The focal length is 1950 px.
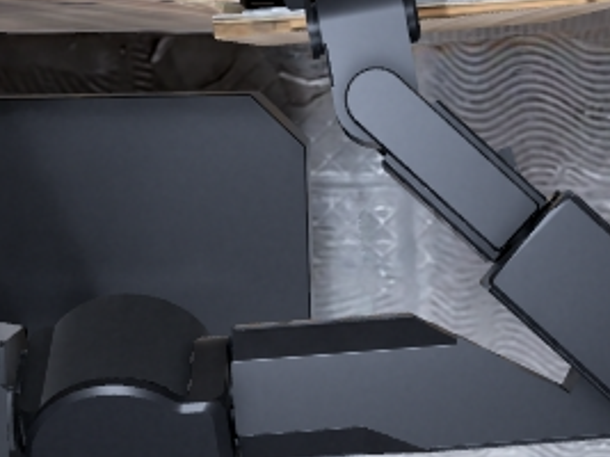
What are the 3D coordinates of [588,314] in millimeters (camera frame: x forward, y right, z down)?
(1257, 184, 56)

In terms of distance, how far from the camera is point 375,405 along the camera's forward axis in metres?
1.285

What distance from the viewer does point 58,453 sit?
128.6 centimetres

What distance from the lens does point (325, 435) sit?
129.1 cm

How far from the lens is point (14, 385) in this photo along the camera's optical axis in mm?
1311

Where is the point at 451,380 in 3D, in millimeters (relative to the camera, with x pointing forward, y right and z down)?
(1282, 96, 100)

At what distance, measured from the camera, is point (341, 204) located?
250.4 cm

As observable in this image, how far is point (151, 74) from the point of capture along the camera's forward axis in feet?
8.188

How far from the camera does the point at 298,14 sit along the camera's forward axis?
1537 mm

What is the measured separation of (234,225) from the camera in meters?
2.265

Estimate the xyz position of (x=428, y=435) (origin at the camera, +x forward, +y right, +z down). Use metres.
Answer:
(1.283, 0.081, 0.137)

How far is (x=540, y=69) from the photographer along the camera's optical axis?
2.483 meters
